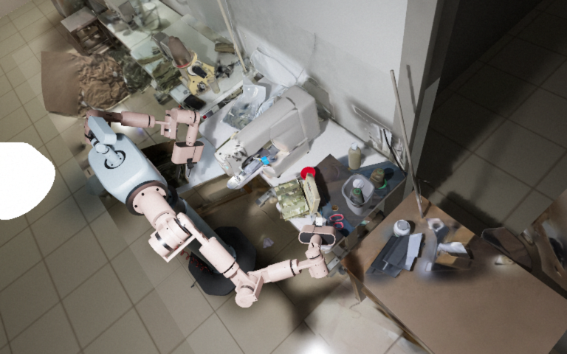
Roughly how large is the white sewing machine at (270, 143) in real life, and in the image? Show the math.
Real size ≈ 61.2 cm
Edge pixels: (226, 185), (315, 102)
Size in the image = √((315 - 226)² + (185 - 102)²) = 122 px
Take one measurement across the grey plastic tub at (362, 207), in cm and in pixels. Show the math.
Real size ≈ 15.6 cm
Edge pixels: (347, 204), (371, 180)
Size in the image = √((371 - 347)² + (204 - 180)²) = 34 px
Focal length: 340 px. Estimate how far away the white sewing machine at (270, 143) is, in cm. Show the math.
Distance = focal length · real size / size in the image = 340 · 61.2 / 122 = 170.6 cm
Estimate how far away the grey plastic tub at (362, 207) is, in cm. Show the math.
Distance = focal length · real size / size in the image = 340 · 15.6 / 34 = 156.0 cm
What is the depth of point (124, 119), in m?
1.646
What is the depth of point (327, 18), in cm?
146.4
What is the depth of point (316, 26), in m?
1.564
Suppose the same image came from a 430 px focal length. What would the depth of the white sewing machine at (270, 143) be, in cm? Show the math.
Distance = focal length · real size / size in the image = 430 · 61.2 / 122 = 215.7 cm
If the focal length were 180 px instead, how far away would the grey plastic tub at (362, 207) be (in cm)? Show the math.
Distance = focal length · real size / size in the image = 180 · 15.6 / 34 = 82.6 cm
